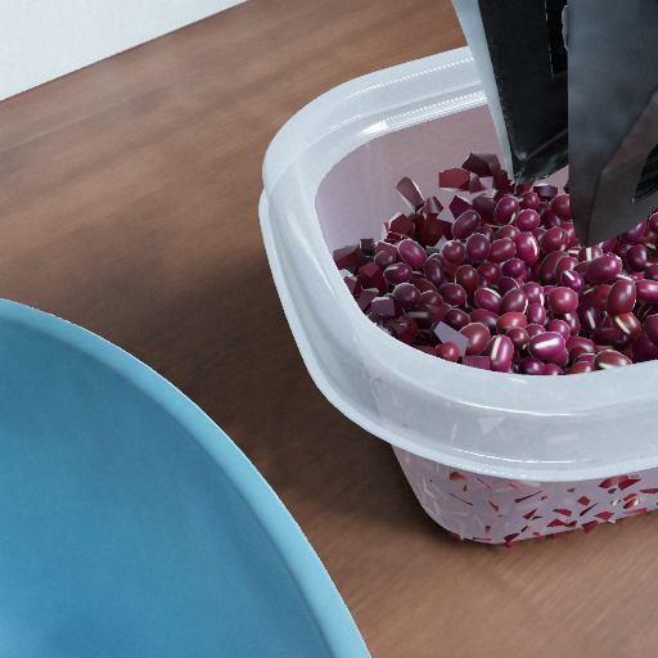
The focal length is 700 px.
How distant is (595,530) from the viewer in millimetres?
162

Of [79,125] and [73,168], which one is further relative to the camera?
[79,125]

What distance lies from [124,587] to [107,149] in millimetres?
261

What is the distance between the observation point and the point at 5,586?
0.114m

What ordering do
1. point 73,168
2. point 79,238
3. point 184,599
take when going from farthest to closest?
1. point 73,168
2. point 79,238
3. point 184,599

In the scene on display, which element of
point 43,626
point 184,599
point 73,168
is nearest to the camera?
point 184,599

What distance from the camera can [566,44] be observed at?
9.4 centimetres

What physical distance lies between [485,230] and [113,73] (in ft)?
0.918

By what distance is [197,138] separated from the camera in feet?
1.042

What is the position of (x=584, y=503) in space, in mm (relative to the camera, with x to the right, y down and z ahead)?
(52, 35, 142)

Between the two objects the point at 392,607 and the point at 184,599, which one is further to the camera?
the point at 392,607

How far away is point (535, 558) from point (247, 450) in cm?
7.8

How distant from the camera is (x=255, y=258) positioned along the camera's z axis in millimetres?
250

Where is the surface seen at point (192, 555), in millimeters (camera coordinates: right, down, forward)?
(-15, 25, 78)

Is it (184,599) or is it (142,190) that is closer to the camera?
(184,599)

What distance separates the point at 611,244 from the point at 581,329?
2.4cm

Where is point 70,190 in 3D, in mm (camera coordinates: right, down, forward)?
(-111, -59, 299)

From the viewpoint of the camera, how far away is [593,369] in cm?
14.0

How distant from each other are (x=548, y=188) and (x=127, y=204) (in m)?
0.171

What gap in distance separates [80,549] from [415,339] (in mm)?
83

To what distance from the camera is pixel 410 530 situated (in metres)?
0.168

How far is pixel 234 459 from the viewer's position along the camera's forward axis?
6.1 cm

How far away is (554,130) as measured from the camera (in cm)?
14.2
